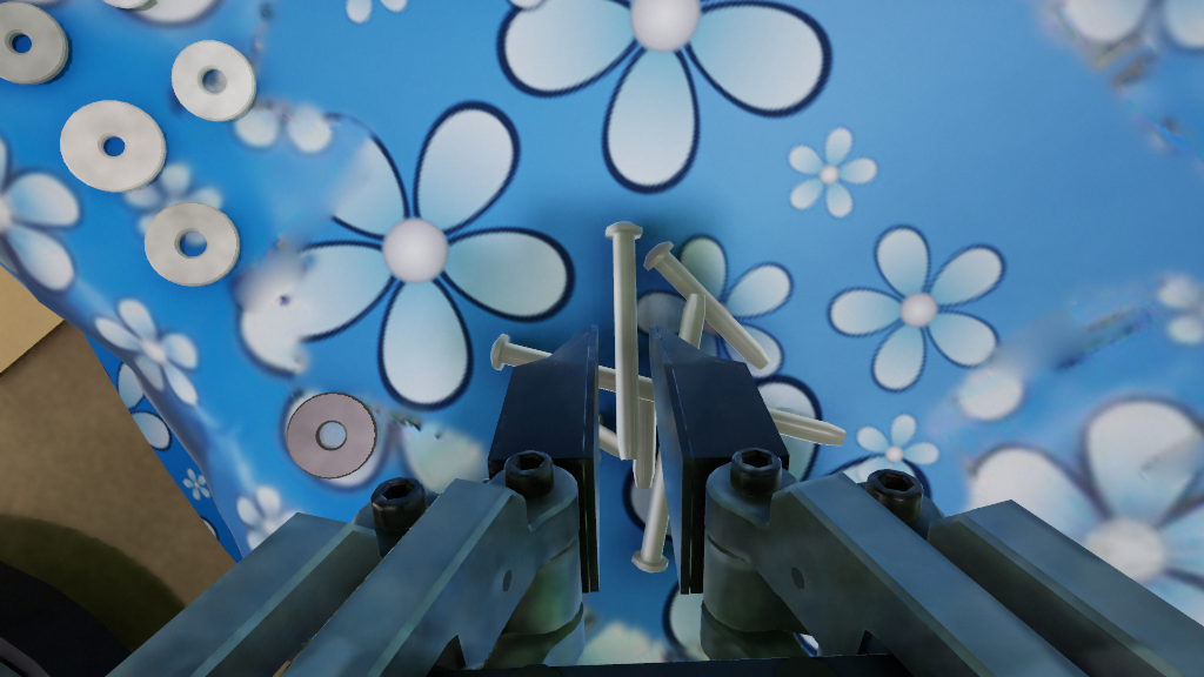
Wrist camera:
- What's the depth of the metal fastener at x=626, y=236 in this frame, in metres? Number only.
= 0.143
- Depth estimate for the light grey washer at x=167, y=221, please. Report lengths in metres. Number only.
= 0.142
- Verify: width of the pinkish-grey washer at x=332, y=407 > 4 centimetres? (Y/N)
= N
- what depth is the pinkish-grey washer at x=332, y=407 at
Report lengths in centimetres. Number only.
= 14.6
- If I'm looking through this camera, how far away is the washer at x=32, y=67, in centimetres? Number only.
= 13.6
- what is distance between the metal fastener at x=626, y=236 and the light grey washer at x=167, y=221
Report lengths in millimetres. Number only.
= 96
